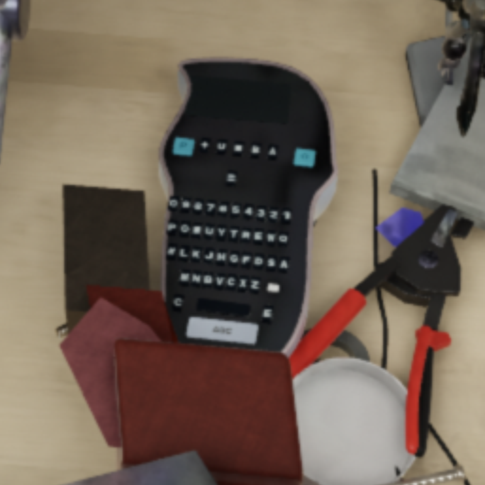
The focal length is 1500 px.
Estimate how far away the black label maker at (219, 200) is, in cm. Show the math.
Actual size ~ 9.3 cm
Endpoints: (164, 194), (320, 213)
Size in pixels = sqrt((320 - 164)**2 + (213 - 194)**2) = 157 px
Depth = focal length * actual size / size in pixels = 1500 * 9.3 / 157 = 88.9 cm
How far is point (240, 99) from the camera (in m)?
0.901
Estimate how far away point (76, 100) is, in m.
0.964
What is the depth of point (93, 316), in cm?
74.7
